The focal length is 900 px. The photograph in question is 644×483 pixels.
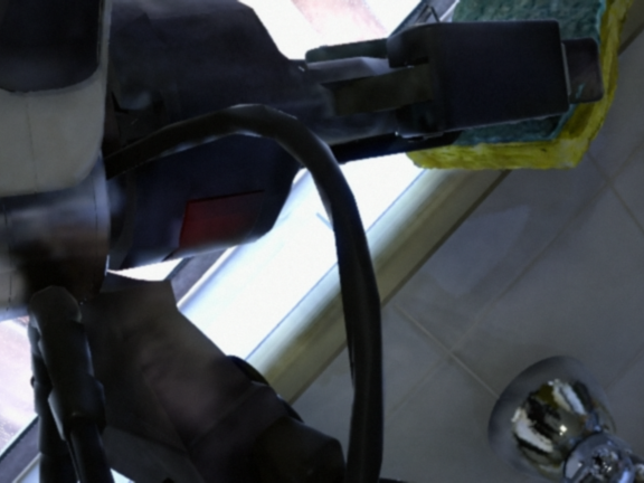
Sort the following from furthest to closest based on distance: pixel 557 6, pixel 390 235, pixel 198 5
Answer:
pixel 390 235 → pixel 557 6 → pixel 198 5

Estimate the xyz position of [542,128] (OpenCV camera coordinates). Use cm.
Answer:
(7.3, -3.8, 29.7)

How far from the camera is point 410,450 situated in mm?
440

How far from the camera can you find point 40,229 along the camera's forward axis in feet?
0.669

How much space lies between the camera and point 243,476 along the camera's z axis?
0.190 m

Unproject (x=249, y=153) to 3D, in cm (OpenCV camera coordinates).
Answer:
(-1.9, -2.3, 23.6)

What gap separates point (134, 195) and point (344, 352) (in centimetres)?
19.2

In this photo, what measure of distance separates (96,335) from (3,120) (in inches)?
2.90

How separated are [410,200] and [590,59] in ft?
0.374

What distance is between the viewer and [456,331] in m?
0.420

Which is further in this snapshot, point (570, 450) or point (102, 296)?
point (570, 450)

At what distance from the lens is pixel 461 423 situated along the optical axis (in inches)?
17.63

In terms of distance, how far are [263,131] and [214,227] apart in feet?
0.247

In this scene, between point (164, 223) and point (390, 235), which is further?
point (390, 235)

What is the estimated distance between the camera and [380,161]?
1.397 feet

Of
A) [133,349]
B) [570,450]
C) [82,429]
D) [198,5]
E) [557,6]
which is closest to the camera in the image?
[82,429]

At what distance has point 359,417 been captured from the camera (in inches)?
5.64

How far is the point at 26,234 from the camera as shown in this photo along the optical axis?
20.3cm

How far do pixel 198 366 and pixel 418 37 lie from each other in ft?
0.317

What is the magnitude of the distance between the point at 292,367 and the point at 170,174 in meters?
0.183

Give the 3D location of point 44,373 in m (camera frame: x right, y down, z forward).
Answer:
(-0.074, 0.035, 0.242)

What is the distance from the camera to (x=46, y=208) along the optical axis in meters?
0.203

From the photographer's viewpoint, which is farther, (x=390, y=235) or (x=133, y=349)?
(x=390, y=235)
